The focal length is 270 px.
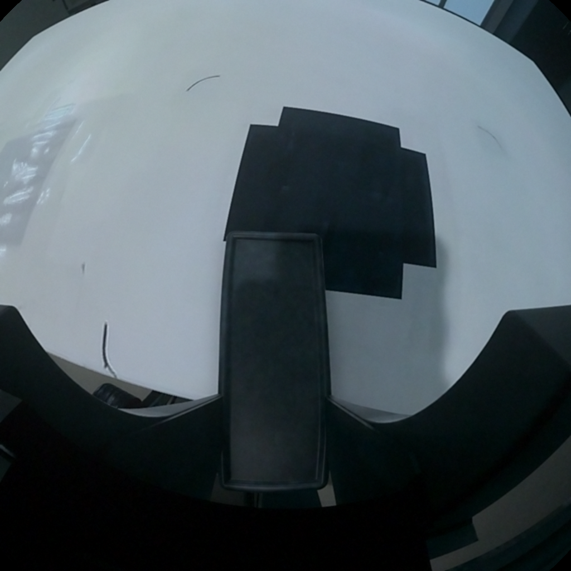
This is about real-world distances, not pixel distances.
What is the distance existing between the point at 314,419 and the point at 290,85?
0.842 feet

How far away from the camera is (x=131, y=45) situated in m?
0.219

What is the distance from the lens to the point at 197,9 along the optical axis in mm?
241

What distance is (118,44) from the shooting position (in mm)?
222

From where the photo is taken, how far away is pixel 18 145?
18.4 cm

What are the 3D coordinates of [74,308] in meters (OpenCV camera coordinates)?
(-0.153, 0.016, 0.152)

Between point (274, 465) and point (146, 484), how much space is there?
0.369 feet

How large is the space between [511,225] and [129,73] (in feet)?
1.416

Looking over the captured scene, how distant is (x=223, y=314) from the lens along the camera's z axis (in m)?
0.119

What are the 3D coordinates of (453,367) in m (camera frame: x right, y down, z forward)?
(0.115, 0.056, 0.153)

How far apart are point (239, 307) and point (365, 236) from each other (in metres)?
0.096

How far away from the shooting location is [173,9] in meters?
0.245

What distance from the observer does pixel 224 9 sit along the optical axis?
0.786 feet

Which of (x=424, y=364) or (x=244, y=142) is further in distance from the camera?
(x=244, y=142)

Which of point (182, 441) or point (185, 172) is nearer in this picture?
point (182, 441)

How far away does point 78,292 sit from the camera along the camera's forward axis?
154 millimetres

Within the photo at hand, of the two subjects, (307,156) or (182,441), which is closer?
(182,441)

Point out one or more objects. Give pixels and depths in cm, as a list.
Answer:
- black rectangular box (254,304): 12.3 cm
